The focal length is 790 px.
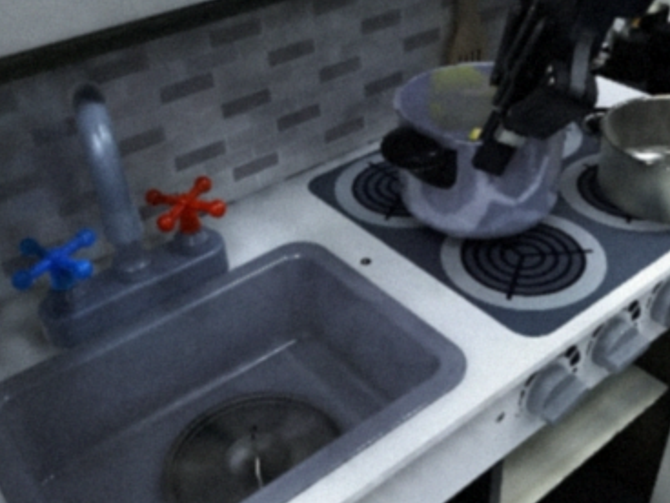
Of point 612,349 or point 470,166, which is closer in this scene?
point 470,166

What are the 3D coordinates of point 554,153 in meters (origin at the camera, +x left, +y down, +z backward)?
(-0.149, -0.066, -0.526)

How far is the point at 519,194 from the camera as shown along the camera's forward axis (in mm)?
527

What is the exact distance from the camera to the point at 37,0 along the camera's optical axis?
367 millimetres

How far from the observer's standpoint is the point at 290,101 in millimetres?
634

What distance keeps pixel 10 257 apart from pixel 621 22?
2.231 feet

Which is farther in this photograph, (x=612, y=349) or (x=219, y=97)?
(x=219, y=97)

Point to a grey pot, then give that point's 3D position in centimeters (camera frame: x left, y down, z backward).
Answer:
(457, 190), at (-8.3, -4.1, -52.7)

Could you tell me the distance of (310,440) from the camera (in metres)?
0.530

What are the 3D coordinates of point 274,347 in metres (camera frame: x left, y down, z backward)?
(0.046, 0.073, -0.608)

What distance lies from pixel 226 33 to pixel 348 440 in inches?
12.02

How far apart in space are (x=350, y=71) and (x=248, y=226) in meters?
0.159

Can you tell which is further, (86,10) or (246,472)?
(246,472)

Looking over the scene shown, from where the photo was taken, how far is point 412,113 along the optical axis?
1.941 feet

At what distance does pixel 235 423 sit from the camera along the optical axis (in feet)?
1.794

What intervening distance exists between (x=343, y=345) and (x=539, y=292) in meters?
0.150

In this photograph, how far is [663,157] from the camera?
2.144 ft

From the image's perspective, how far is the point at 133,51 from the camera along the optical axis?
53.6 cm
